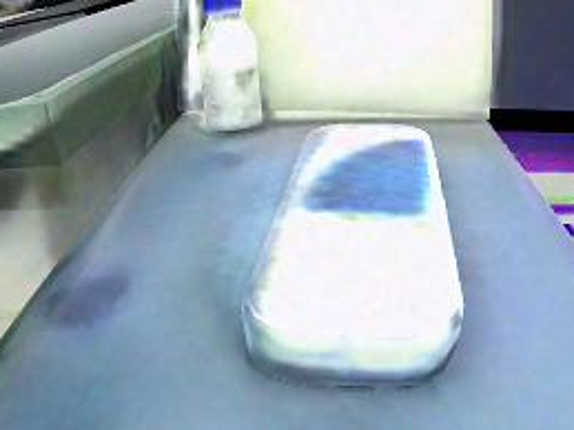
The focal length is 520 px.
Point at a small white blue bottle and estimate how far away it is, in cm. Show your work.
Location: (222, 65)
Edge pixels: (224, 13), (234, 132)
Size in the image = sqrt((234 - 224)**2 + (132 - 13)**2) = 119 px
Real size ~ 5.3 cm
Distance = focal length * real size / size in the image = 520 * 5.3 / 119 = 23.2 cm
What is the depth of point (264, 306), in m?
0.099
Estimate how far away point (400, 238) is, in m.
0.118
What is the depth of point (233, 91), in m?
0.219
